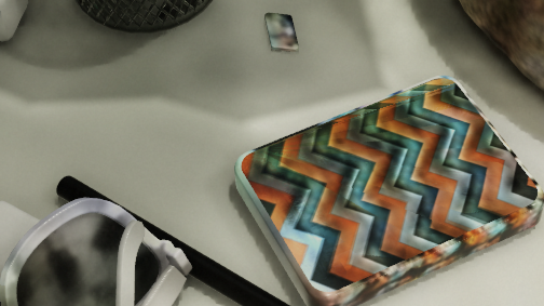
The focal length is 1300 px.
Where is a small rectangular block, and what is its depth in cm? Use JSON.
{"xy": [280, 34], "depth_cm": 59.4}
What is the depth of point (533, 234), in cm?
52.9
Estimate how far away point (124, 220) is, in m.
0.488
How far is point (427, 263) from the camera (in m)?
0.507
